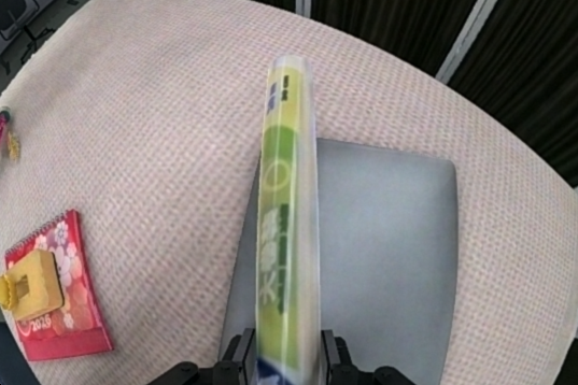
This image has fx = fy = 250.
required vertical end effector shift to the red calendar seen at (x=70, y=329), wrist frame	73mm down
fingers to the yellow sponge seen at (x=43, y=296) forward along the gripper's pointing direction	24mm
L/R of the yellow sponge seen at (x=43, y=296) w.r.t. gripper	left
